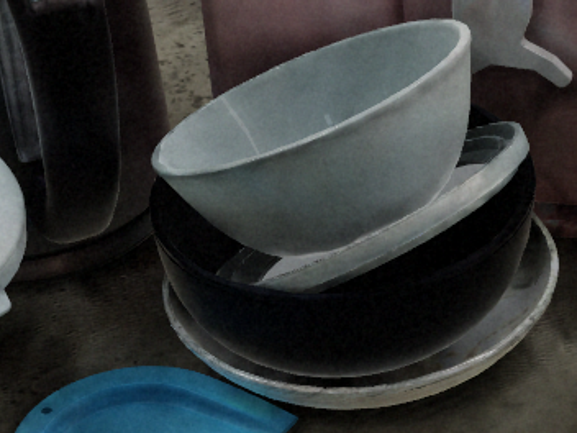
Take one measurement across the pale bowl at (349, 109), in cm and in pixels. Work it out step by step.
Physical size ≈ 12.8 cm
Edges: (198, 213), (470, 77)
Apparent size = √((470 - 198)² + (213 - 77)²) = 304 px
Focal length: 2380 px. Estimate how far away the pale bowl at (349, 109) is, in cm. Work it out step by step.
Distance = focal length × physical size / apparent size = 2380 × 12.8 / 304 = 100.2 cm
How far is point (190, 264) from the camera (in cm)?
101.0
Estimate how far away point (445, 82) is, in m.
0.98
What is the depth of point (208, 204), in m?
1.01
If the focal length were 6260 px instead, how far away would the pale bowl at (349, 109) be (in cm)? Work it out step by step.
Distance = focal length × physical size / apparent size = 6260 × 12.8 / 304 = 263.6 cm
